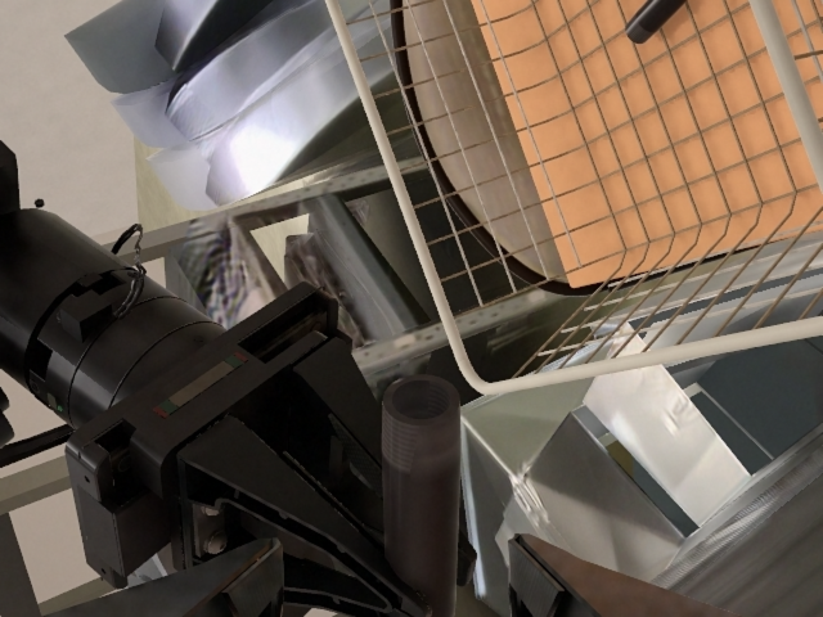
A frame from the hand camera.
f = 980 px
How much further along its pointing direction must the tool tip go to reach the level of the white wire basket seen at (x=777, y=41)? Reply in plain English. Something like 0.287 meters.
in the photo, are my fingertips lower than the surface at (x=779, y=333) Yes.
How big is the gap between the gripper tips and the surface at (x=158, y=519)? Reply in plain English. Approximately 0.113 meters.
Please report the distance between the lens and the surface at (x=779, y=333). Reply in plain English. That's 0.508 meters.
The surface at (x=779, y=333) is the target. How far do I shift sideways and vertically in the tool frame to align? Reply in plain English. The gripper should go 0.194 meters right and 0.038 meters down.
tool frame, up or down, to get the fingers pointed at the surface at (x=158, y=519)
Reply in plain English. It's down in the gripper's frame.
